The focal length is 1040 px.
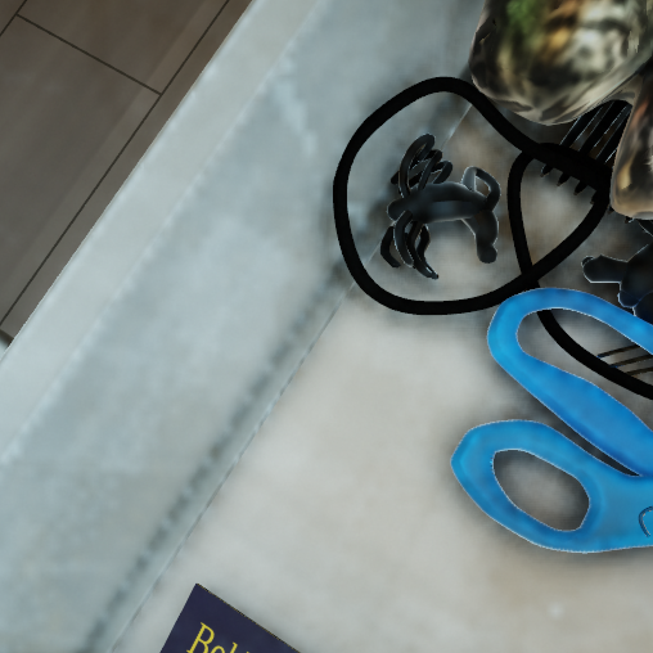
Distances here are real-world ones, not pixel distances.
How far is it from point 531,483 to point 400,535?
0.04 metres

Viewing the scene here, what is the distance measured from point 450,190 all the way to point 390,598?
0.10m

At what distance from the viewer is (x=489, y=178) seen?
10.83 inches

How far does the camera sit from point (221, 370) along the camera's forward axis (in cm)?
25.4

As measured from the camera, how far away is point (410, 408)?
26.4 centimetres

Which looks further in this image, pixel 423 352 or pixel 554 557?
pixel 423 352

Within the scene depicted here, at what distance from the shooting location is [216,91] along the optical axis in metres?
0.22

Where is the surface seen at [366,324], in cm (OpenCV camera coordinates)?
(1.1, 0.0, 27.3)

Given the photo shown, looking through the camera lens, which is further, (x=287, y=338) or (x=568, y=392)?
(x=287, y=338)

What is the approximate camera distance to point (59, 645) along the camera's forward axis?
249mm

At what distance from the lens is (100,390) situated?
221mm

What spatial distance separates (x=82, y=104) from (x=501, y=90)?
2.802ft

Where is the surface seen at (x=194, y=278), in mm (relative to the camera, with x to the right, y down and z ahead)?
(-29, -11, 230)

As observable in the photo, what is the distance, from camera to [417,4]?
25.4cm

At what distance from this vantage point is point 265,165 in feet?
0.77

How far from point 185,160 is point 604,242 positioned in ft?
0.37

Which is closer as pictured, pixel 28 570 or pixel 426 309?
pixel 28 570
